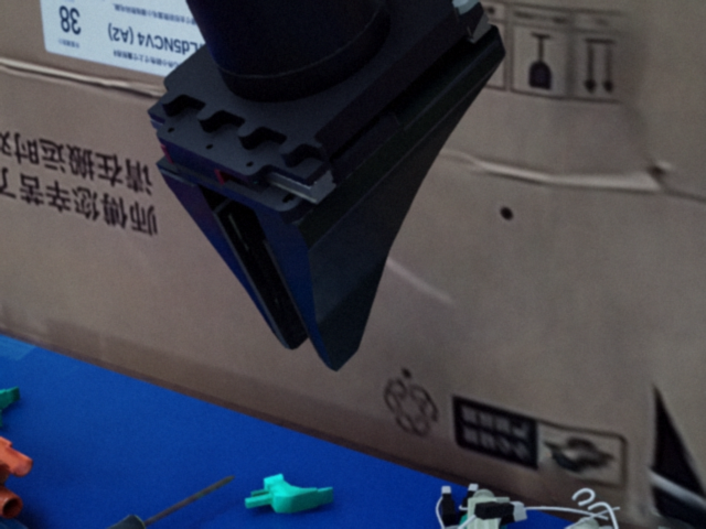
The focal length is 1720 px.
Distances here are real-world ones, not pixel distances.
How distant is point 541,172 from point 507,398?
0.411 ft

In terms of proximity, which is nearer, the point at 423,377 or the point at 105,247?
the point at 423,377

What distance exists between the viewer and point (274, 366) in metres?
0.905

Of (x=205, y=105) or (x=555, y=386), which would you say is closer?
(x=205, y=105)

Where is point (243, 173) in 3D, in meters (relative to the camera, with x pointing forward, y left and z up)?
(0.515, 0.033, 0.027)

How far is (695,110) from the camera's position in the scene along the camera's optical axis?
717 millimetres

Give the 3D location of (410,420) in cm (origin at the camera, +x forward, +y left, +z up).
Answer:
(86.5, -2.9, -7.9)

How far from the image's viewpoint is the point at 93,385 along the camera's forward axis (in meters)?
0.937

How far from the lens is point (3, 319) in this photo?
1.021 metres

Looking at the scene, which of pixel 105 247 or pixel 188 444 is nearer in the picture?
pixel 188 444

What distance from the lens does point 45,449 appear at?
2.875 feet

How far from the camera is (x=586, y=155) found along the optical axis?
742 millimetres

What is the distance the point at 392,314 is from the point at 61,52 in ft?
0.736

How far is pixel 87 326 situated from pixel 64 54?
16.9 centimetres

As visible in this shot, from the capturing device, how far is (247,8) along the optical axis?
502 mm

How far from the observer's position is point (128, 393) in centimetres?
92.7

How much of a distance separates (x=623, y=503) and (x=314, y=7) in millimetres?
392

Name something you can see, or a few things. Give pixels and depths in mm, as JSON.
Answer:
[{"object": "small black block", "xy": [482, 511], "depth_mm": 746}]
